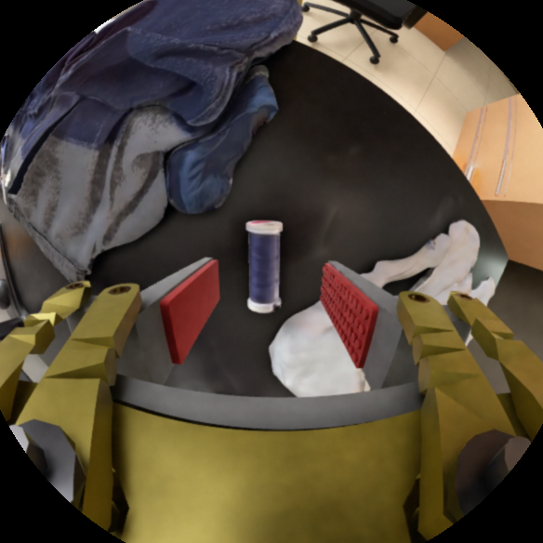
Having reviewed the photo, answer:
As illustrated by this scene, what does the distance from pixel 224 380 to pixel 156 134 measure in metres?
0.208

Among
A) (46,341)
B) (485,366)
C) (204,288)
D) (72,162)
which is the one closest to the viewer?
(46,341)

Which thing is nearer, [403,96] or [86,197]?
[86,197]

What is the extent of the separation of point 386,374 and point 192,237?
5.60 inches

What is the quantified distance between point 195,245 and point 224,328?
0.069m

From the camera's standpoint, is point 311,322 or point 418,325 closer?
point 418,325

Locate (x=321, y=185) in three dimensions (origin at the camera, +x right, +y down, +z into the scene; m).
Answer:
(0.034, -0.060, 0.135)

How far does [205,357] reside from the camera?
17.0 cm

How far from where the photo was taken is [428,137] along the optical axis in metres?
0.120

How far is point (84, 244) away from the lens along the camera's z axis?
0.133 meters

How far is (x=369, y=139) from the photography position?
0.125 meters

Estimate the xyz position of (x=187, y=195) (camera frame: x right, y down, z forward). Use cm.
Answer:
(-5.5, -5.0, 12.5)

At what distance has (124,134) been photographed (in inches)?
3.95

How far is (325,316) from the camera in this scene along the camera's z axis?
143 millimetres

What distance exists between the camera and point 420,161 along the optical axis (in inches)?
4.99

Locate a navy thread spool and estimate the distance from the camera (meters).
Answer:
[262, 272], 0.131 meters

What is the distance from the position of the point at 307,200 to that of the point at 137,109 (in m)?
0.145

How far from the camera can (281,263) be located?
0.149 meters

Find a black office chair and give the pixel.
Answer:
(374, 59)
